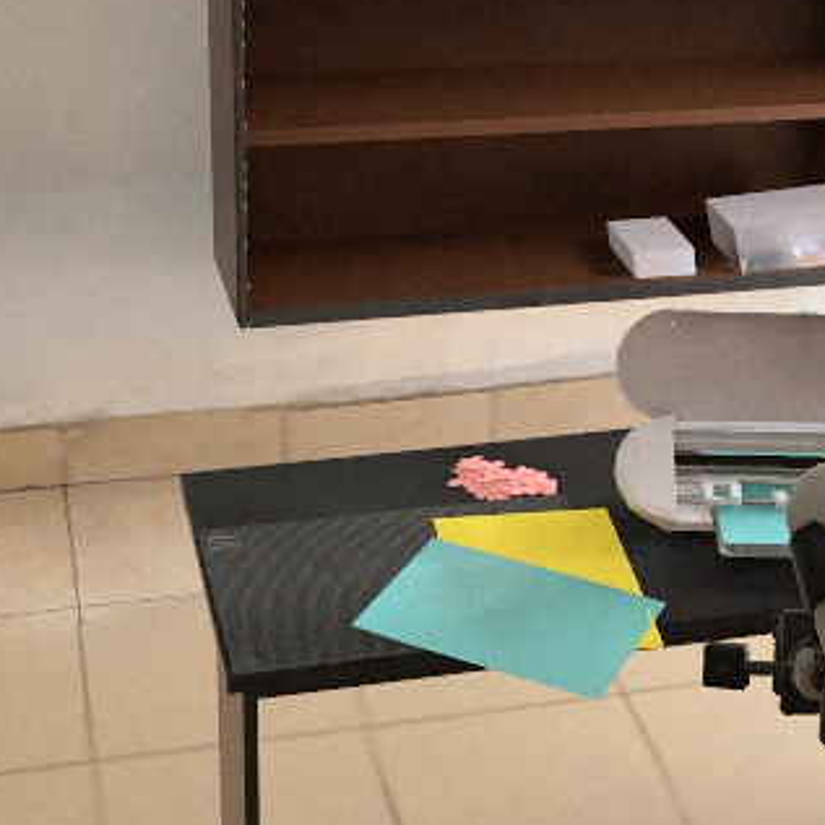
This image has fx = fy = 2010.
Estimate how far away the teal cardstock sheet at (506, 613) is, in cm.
234.9
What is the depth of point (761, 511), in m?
2.405
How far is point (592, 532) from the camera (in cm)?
240.3
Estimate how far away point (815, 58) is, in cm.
389.8
